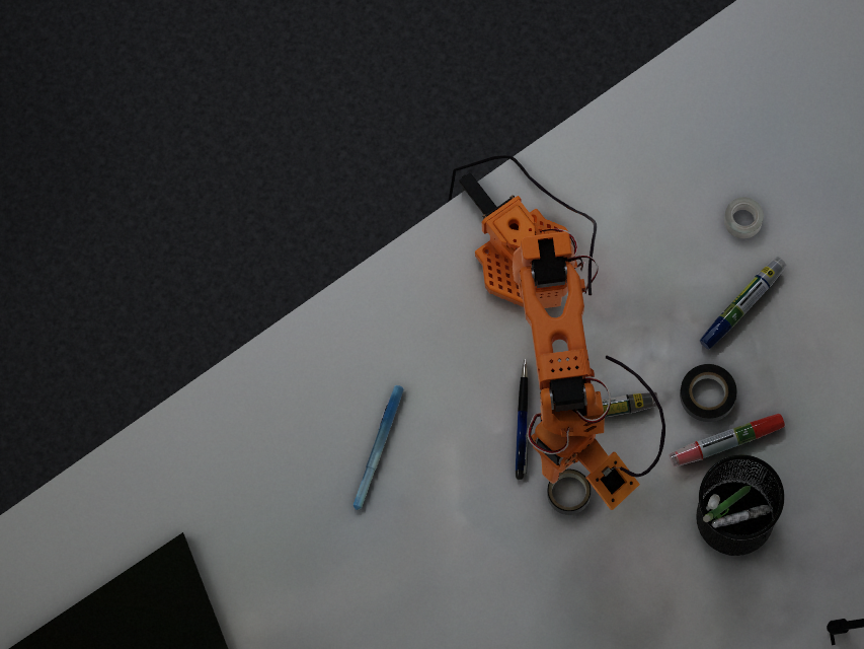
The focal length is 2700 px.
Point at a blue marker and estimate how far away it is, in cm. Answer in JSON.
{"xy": [761, 278], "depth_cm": 298.2}
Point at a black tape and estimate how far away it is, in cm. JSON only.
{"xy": [707, 416], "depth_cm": 294.1}
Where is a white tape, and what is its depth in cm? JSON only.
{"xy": [732, 227], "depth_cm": 300.0}
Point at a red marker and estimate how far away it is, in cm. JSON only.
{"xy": [734, 437], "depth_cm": 293.1}
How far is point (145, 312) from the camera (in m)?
3.754
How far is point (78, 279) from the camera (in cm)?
376.7
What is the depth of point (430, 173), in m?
3.814
